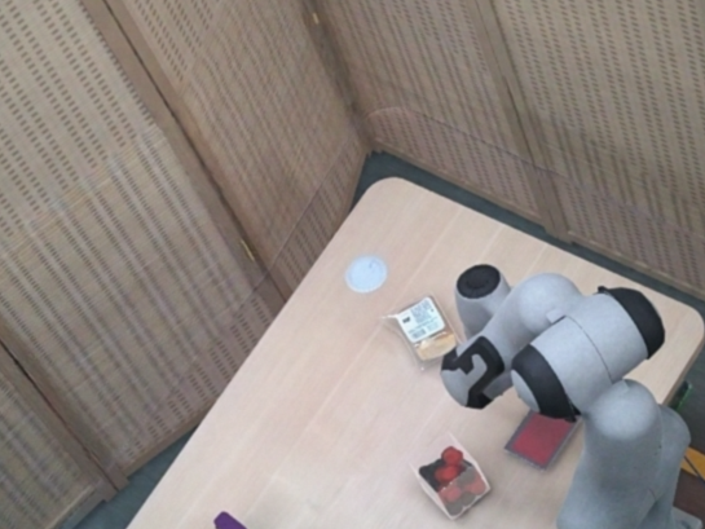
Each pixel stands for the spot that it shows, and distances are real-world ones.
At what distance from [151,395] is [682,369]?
128.0 centimetres

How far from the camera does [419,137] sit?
187.14 inches

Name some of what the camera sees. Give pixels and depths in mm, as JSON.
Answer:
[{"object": "purple toy block", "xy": [229, 527], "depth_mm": 3644}, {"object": "clear box", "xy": [453, 468], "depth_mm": 3565}, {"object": "white round disc", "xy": [374, 273], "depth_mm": 3918}, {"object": "bread", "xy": [430, 340], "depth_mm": 3769}]

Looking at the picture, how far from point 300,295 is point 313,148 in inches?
30.03

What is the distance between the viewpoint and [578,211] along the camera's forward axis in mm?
4556

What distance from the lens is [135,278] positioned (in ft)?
13.911

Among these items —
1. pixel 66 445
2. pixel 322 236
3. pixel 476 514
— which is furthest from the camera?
pixel 322 236

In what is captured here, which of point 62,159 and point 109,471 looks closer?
point 62,159

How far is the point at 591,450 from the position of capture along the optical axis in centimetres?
303.0

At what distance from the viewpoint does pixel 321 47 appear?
15.110ft

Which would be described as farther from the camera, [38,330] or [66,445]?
[66,445]

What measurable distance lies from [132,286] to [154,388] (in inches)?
13.23

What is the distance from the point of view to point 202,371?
14.994 feet

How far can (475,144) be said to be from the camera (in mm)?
4596

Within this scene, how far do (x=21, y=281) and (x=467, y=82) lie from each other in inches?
38.28

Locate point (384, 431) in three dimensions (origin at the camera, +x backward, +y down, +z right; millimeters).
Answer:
(-3754, 283, 55)

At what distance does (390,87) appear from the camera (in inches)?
182.30

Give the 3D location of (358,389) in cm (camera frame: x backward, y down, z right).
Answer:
(-380.8, 21.6, 1.1)
